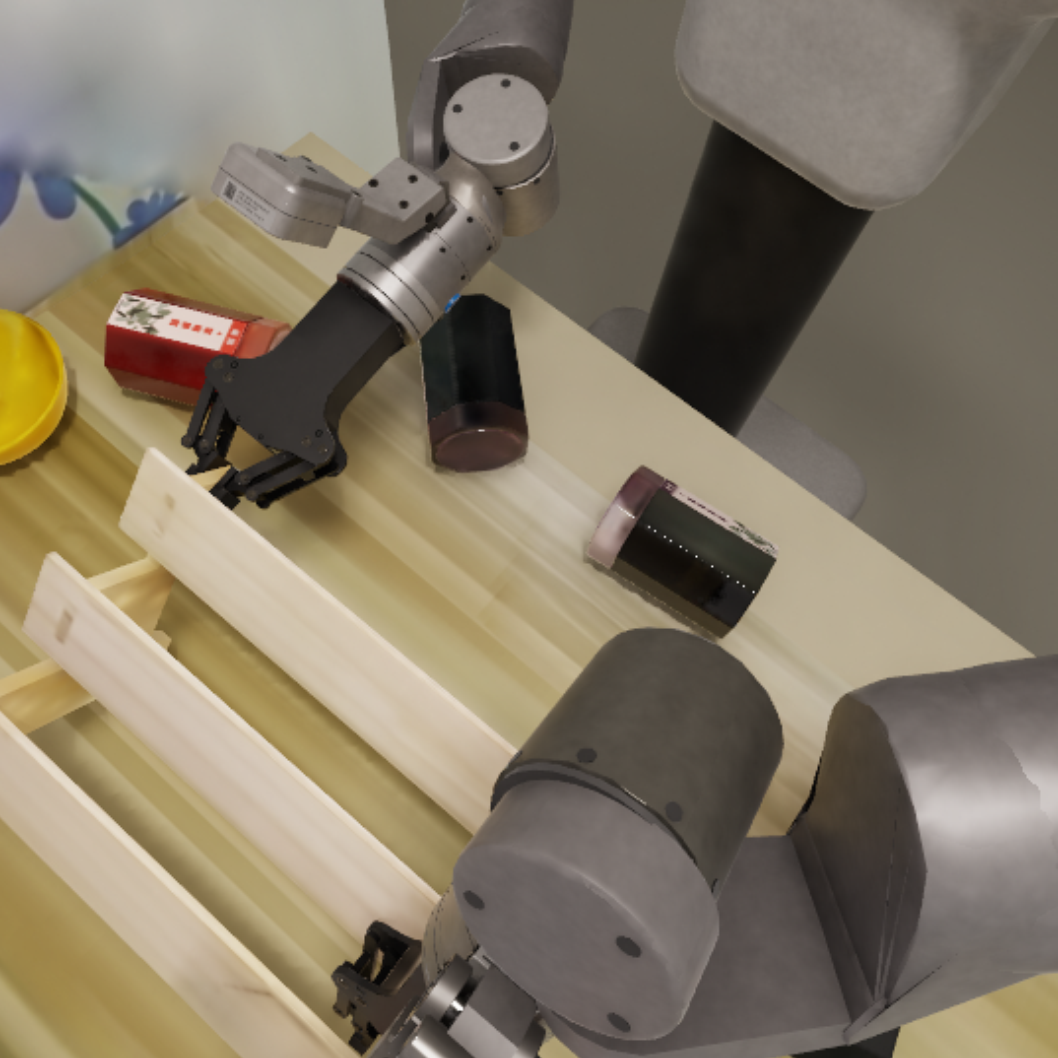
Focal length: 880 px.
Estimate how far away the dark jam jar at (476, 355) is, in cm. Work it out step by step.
Real span ≈ 6.9 cm
Endpoints: (421, 361), (515, 351)
Span in the image = √((515 - 421)² + (361 - 351)²) = 95 px
Depth = focal length · real span / span in the image = 880 · 6.9 / 95 = 63.9 cm
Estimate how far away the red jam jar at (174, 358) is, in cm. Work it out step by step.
Real span ≈ 7.2 cm
Endpoints: (165, 397), (190, 299)
Span in the image = √((190 - 165)² + (397 - 299)²) = 101 px
Depth = focal length · real span / span in the image = 880 · 7.2 / 101 = 62.7 cm
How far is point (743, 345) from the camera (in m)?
0.718
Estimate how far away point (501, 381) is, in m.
0.620
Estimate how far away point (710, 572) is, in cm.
57.4
